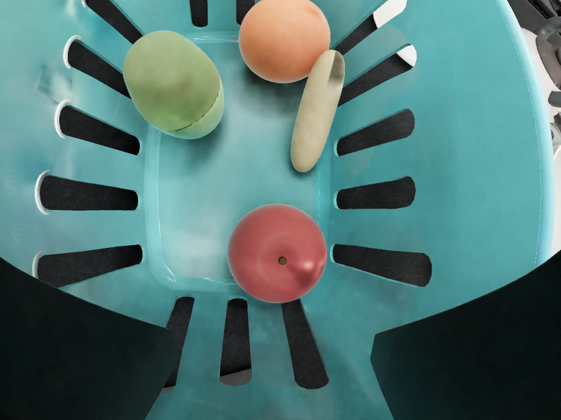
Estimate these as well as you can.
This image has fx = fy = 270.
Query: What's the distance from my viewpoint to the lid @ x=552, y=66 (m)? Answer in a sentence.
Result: In this image, the depth of the lid @ x=552, y=66 is roughly 0.122 m.
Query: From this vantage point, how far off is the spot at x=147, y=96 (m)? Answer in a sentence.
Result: The spot at x=147, y=96 appears at a camera distance of 0.099 m.
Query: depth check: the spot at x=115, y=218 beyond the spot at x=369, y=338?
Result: yes
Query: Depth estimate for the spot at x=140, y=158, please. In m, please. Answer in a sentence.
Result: The camera depth at the spot at x=140, y=158 is 0.147 m.
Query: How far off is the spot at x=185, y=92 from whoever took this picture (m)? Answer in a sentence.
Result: The spot at x=185, y=92 sits 0.105 m from the camera.
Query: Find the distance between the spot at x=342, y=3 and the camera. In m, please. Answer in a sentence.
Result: The camera sees the spot at x=342, y=3 at a depth of 0.126 m.
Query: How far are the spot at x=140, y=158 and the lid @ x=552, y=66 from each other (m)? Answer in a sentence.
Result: The straight-line distance between the spot at x=140, y=158 and the lid @ x=552, y=66 is 0.338 m.
